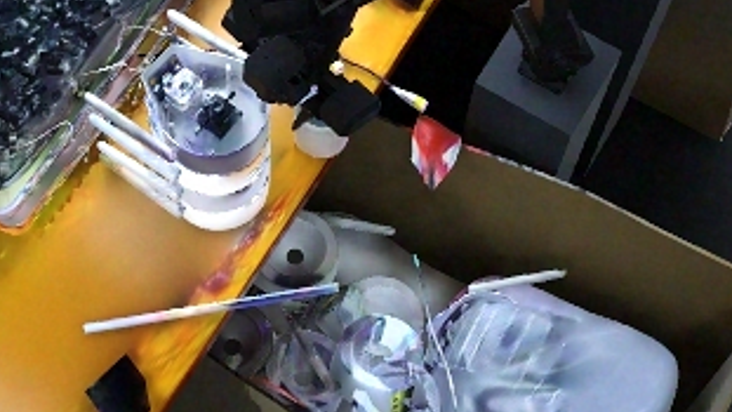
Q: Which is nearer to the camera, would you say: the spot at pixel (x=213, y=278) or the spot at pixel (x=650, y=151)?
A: spot at pixel (x=213, y=278)
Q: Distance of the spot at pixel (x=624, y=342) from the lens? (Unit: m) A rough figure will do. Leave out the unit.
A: 2.3
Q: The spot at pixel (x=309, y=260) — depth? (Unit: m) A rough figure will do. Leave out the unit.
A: 2.5
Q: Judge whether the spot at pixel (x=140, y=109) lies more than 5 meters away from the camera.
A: no
